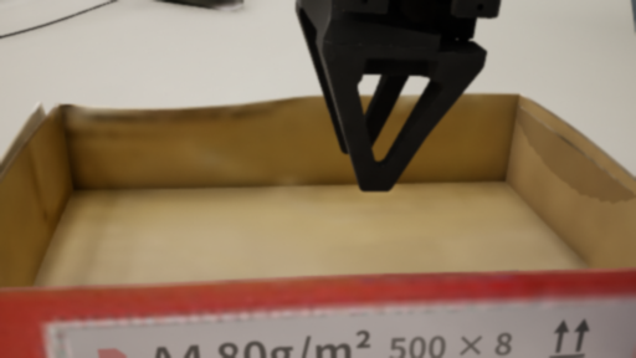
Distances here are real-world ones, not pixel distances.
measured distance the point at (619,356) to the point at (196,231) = 24.9 cm
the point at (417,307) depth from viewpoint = 29.4 cm
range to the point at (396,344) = 29.9 cm
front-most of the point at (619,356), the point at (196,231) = The point at (619,356)
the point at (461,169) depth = 52.4 cm
